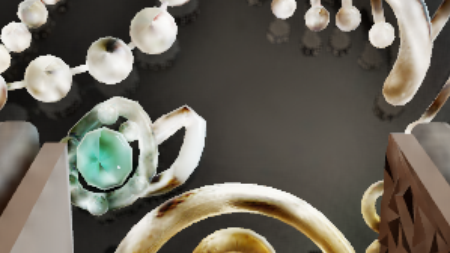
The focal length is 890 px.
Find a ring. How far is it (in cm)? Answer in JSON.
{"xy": [115, 155], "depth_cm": 11.5}
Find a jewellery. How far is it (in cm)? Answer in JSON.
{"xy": [414, 42], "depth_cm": 11.8}
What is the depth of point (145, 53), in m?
0.124
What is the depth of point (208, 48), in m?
0.125
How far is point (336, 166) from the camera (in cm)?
12.2
